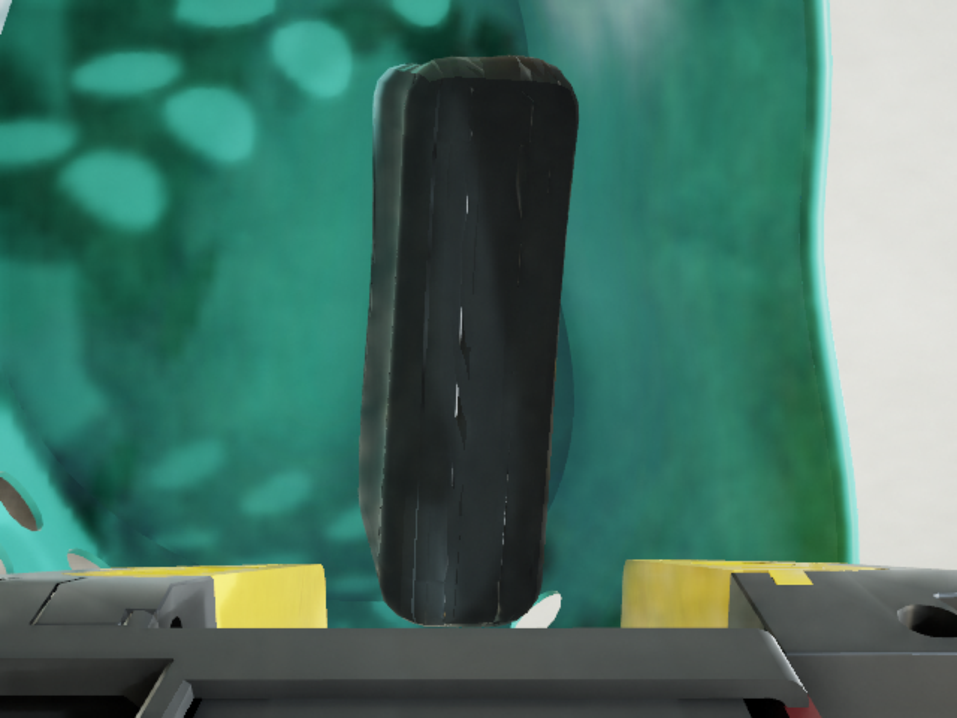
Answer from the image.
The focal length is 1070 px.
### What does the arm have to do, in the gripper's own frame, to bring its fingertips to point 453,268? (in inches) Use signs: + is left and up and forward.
(0.2, 2.0, 0.7)

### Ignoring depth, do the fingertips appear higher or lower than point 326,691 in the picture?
Higher.

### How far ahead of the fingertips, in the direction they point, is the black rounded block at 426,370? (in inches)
0.7

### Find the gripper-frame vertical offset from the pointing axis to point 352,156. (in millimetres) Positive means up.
69

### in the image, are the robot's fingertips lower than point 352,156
Yes.

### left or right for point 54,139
left

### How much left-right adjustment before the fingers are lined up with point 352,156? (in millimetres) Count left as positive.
27

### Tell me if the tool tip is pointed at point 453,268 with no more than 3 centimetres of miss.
No.

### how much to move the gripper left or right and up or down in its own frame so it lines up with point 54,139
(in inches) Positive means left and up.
(3.4, 2.8)

